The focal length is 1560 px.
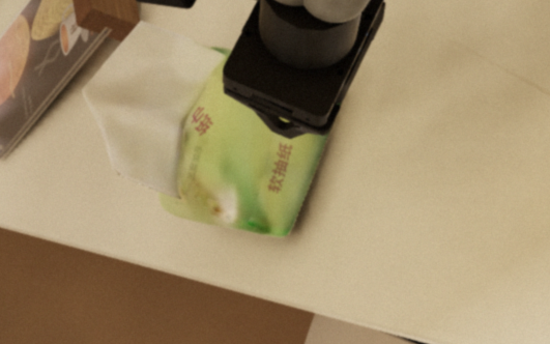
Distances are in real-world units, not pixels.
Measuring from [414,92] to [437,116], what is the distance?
0.031m

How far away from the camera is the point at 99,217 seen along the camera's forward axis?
1.250m

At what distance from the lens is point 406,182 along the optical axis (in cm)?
101.5

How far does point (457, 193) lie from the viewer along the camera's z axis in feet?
3.214

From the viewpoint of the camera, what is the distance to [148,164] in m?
1.057

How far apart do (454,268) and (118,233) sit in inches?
13.85

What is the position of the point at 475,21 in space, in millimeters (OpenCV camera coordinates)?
(131, -98, 1018)

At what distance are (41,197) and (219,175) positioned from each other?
0.318 metres

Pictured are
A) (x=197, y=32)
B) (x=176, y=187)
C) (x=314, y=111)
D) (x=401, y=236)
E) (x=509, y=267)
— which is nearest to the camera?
(x=314, y=111)

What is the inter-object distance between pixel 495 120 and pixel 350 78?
0.118 m

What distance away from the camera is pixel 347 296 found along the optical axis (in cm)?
101.9

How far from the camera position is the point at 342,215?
104.9cm

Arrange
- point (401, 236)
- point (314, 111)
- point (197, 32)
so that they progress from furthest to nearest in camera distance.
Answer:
point (197, 32) > point (401, 236) > point (314, 111)

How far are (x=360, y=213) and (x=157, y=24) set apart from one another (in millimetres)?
326

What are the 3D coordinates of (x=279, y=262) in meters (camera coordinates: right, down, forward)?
(0.003, 0.062, 1.078)

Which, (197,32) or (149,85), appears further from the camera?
(197,32)

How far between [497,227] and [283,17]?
202mm

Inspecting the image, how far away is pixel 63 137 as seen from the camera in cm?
132.8

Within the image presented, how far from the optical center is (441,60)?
1029mm

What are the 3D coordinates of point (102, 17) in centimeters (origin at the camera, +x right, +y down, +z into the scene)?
(-14.1, -12.6, 127.4)

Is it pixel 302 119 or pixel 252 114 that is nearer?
pixel 302 119

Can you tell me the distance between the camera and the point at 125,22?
1284 millimetres

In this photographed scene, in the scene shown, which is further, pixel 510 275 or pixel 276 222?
pixel 276 222
